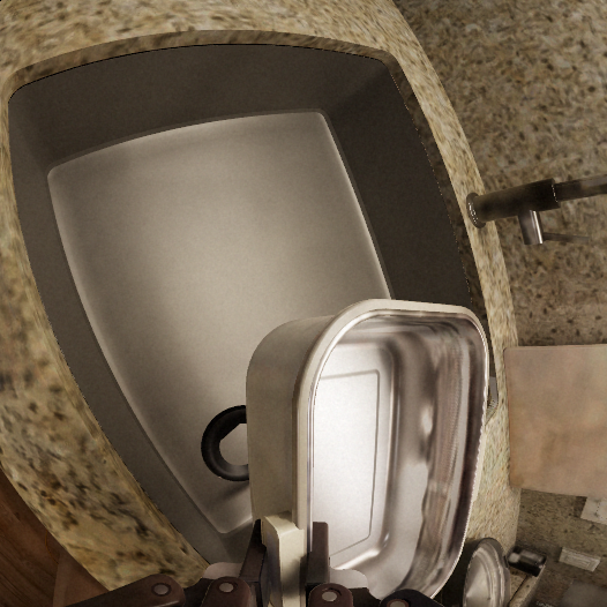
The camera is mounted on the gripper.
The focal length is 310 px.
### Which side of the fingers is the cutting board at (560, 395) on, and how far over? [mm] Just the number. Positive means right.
371

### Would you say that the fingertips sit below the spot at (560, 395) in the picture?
yes

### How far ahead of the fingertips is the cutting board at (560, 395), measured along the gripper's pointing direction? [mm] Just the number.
249

